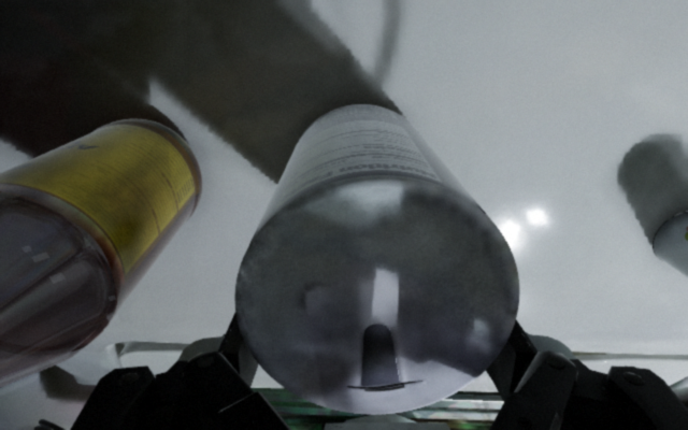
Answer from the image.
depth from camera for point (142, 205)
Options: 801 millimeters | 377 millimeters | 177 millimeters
177 millimeters
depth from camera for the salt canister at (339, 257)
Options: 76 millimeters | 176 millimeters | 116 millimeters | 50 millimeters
116 millimeters
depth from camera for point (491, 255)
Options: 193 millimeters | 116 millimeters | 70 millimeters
116 millimeters
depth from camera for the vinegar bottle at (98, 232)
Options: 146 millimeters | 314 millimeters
146 millimeters
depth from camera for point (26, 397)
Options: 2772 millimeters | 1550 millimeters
1550 millimeters
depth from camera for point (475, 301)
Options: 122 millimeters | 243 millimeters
122 millimeters
